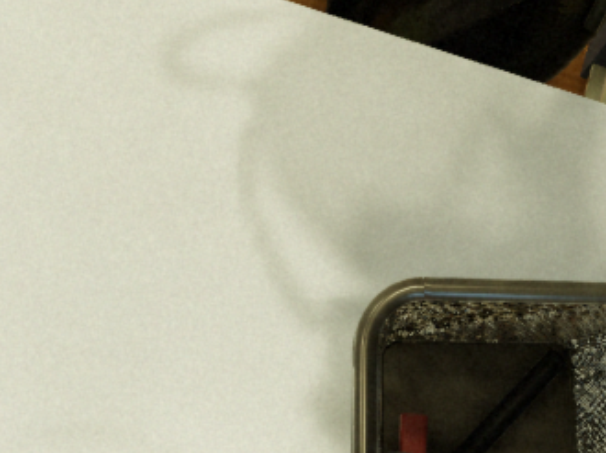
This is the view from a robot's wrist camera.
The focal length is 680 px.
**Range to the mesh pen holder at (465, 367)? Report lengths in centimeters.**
24.2 cm

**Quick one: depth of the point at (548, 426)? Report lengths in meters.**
0.237 m

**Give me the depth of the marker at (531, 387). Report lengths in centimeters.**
23.1 cm

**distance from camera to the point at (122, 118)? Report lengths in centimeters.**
33.5 cm

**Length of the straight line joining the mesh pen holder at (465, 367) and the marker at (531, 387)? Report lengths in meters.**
0.025 m

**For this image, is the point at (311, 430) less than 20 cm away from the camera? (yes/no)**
no

